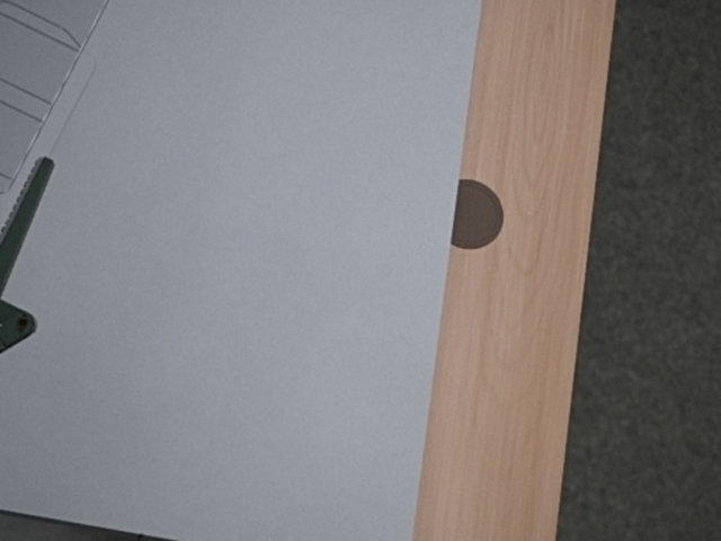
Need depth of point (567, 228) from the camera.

4.9 feet, roughly.

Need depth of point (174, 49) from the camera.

4.7 feet, roughly.

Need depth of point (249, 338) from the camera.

4.6 feet, roughly.

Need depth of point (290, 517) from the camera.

4.5 feet, roughly.

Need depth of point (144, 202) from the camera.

4.6 feet, roughly.

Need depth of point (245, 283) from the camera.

4.6 feet, roughly.

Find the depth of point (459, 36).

Depth: 4.9 feet.

